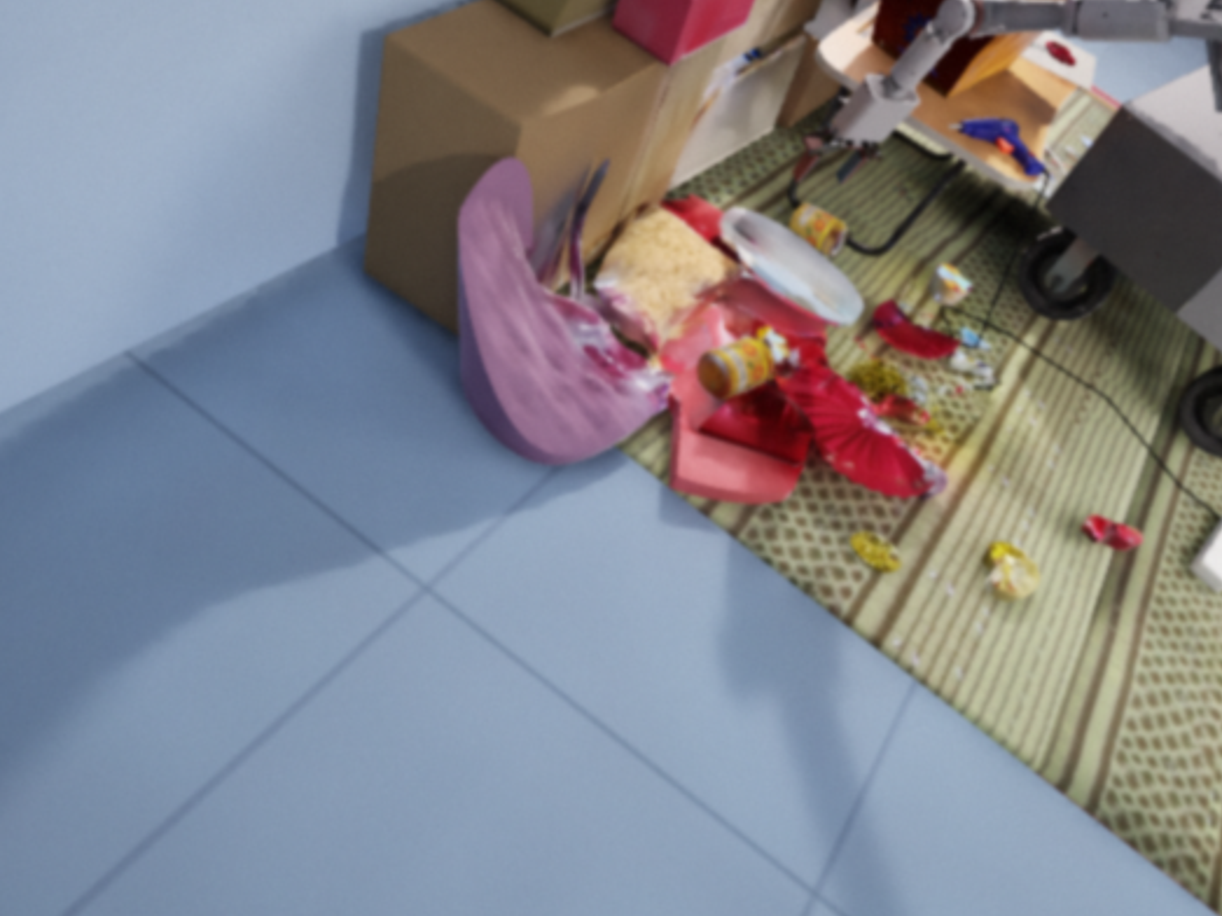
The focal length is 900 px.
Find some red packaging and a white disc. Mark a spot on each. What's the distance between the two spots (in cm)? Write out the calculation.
Red packaging: pixel (762, 419), depth ≈ 118.0 cm
White disc: pixel (832, 293), depth ≈ 146.1 cm
Gap across the image ≈ 26.4 cm
Depth gap = 146.1 - 118.0 = 28.1 cm
Distance = sqrt(gap across the image^2 + depth gap^2) = sqrt(26.4^2 + 28.1^2) = 38.6 cm
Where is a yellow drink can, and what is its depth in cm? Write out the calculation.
Location: (816, 223)
Edges: (796, 210), (842, 245)
Size in pixels = sqrt((842 - 796)^2 + (245 - 210)^2) = 58 px
Actual size ≈ 10.0 cm
Depth = focal length * actual size / size in pixels = 900 * 10.0 / 58 = 155.2 cm
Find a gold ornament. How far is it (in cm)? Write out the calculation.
Location: (1015, 561)
Edges: (986, 551), (1027, 593)
Size in pixels = sqrt((1027 - 986)^2 + (593 - 551)^2) = 59 px
Actual size ≈ 7.6 cm
Depth = focal length * actual size / size in pixels = 900 * 7.6 / 59 = 115.9 cm
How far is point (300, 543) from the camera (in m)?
0.92
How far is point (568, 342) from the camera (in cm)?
109.8
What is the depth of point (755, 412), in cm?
118.5
